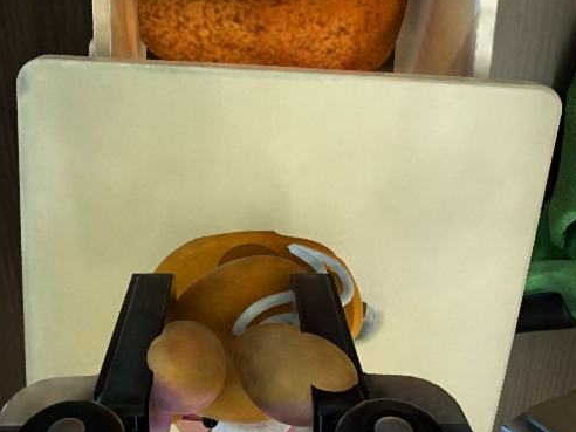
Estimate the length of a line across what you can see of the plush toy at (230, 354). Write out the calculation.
Real span ≈ 2.7 cm
Edges: (148, 348), (353, 364)
Apparent span = √((353 - 148)² + (364 - 348)²) = 206 px
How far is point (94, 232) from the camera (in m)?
0.182
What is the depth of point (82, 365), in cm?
19.5
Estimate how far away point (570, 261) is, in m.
0.272
